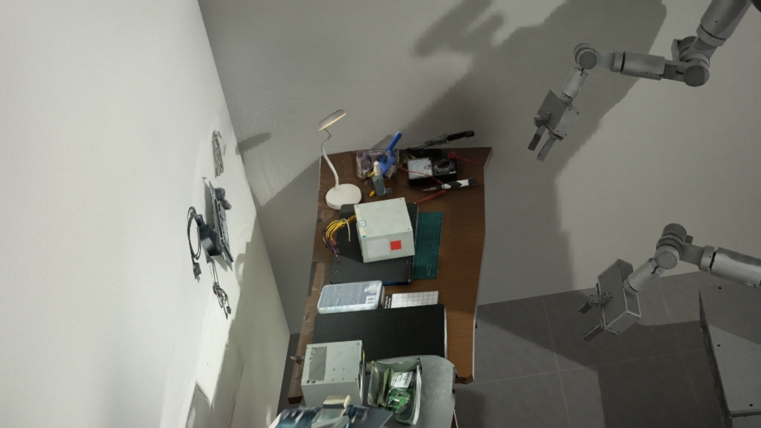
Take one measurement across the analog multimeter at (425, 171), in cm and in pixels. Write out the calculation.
Actual size ≈ 15.0 cm
Opposite edges: (408, 173), (457, 168)
Apparent size = √((457 - 408)² + (173 - 168)²) = 49 px
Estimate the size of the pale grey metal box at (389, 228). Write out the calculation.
Actual size ≈ 14.6 cm
Opposite edges: (359, 234), (410, 225)
Apparent size = √((410 - 359)² + (234 - 225)²) = 52 px
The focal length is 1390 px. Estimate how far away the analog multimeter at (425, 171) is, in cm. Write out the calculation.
Distance = focal length × actual size / apparent size = 1390 × 15.0 / 49 = 425.5 cm
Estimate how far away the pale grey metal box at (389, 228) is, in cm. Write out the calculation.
Distance = focal length × actual size / apparent size = 1390 × 14.6 / 52 = 390.3 cm
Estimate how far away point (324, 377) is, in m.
3.329
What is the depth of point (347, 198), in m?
4.194
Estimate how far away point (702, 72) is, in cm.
392.3
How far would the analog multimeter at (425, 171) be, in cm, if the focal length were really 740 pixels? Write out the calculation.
Distance = focal length × actual size / apparent size = 740 × 15.0 / 49 = 226.5 cm
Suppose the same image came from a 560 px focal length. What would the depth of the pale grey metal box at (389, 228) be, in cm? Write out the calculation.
Distance = focal length × actual size / apparent size = 560 × 14.6 / 52 = 157.2 cm
